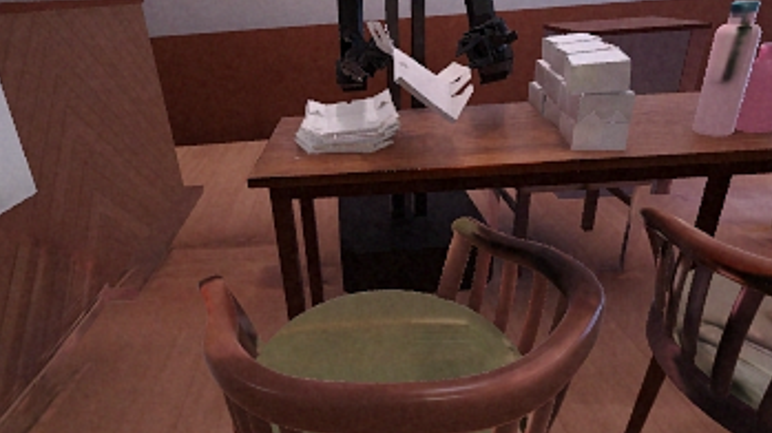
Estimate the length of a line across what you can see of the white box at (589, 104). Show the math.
Real size: about 17.9 cm
Endpoints: (557, 101), (632, 110)
Apparent size = sqrt((632 - 557)^2 + (110 - 101)^2) = 76 px
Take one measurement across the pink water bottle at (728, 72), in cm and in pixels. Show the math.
Real size: about 28.8 cm
Endpoints: (712, 136), (743, 13)
Apparent size = sqrt((743 - 712)^2 + (136 - 13)^2) = 127 px
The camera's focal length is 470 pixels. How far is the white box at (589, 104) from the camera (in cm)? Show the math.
Distance = focal length * real size / apparent size = 470 * 17.9 / 76 = 110.7 cm
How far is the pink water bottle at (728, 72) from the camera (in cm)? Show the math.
Distance = focal length * real size / apparent size = 470 * 28.8 / 127 = 106.6 cm
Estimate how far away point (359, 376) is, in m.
0.842
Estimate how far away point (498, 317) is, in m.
0.955
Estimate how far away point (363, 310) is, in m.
1.018
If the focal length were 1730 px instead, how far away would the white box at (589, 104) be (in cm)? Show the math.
Distance = focal length * real size / apparent size = 1730 * 17.9 / 76 = 407.5 cm
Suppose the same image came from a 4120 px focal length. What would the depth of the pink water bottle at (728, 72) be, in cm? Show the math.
Distance = focal length * real size / apparent size = 4120 * 28.8 / 127 = 934.3 cm
